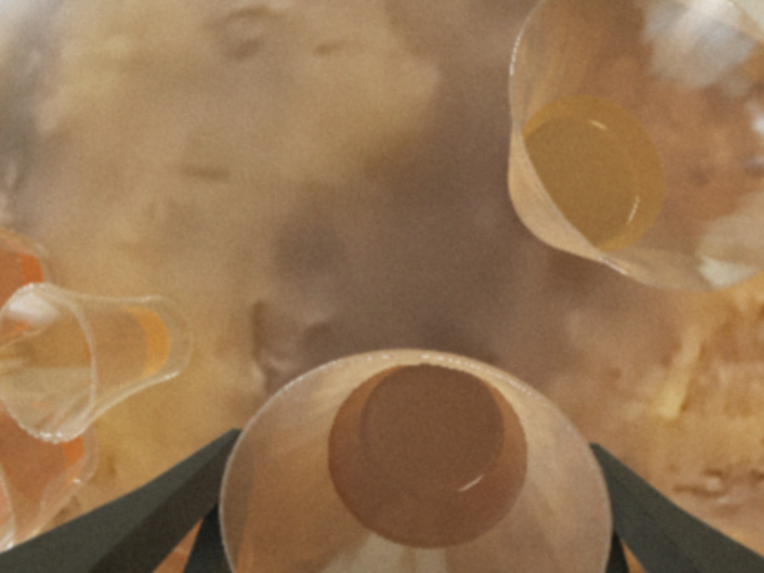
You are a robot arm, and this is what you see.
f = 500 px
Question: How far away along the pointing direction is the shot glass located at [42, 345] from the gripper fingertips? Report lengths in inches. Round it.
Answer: 1in

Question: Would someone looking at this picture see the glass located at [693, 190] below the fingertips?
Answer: No

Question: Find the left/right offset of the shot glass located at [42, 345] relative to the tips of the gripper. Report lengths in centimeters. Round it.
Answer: Left 12cm

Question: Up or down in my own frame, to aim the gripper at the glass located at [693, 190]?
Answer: Up

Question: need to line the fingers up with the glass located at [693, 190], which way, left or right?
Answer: Right

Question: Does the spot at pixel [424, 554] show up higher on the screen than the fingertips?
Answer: No

